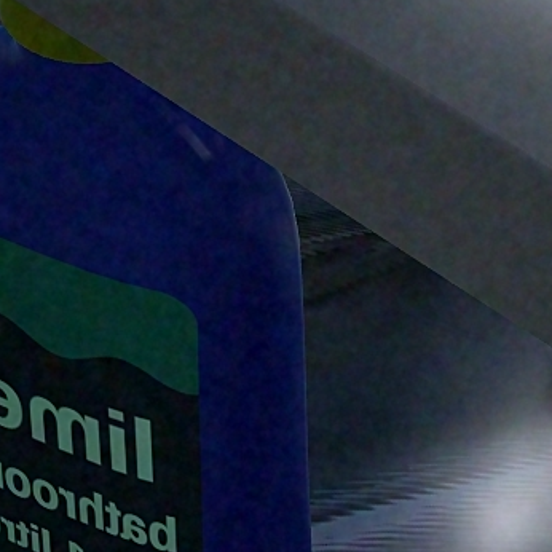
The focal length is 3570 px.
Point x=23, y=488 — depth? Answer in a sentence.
I'd say 829 millimeters.
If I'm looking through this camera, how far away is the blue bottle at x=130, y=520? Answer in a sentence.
Its depth is about 816 millimeters.
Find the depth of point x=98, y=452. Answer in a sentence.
It's roughly 805 millimeters from the lens.
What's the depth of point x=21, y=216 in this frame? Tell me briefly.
766 millimeters, roughly.
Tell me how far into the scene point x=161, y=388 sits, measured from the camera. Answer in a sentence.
It's roughly 781 millimeters from the lens.
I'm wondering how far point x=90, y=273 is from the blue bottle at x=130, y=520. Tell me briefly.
Close to 76 millimeters.
